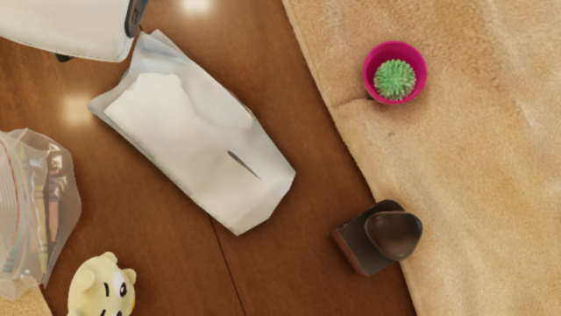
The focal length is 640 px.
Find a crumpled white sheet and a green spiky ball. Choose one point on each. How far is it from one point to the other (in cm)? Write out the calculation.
Crumpled white sheet: at (178, 92), depth ≈ 60.0 cm
Green spiky ball: at (389, 75), depth ≈ 58.1 cm
Gap in the image plane ≈ 19.7 cm
Depth gap = 60.0 - 58.1 = 1.9 cm
Straight-line distance = √(gap in the image plane² + depth gap²) = √(19.7² + 1.9²) = 19.8 cm
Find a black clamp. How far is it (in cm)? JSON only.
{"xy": [394, 233], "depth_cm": 47.8}
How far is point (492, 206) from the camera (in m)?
0.602
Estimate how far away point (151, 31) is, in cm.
62.6
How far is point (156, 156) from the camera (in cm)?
57.6
